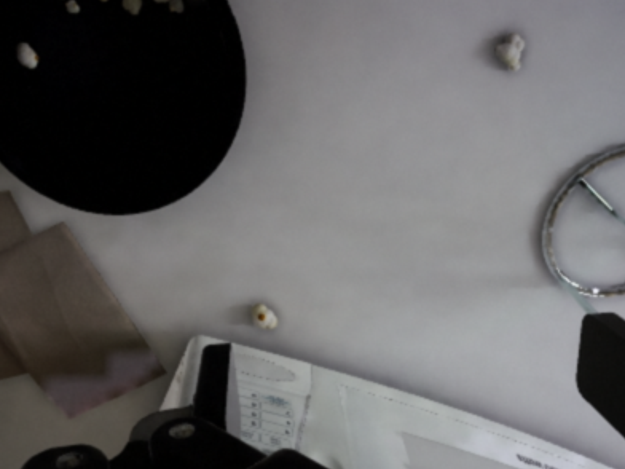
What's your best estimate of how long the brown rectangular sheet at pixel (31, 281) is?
16.2 centimetres
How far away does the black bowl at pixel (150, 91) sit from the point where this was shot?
44.6 centimetres
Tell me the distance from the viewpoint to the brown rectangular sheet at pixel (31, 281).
51.6 centimetres
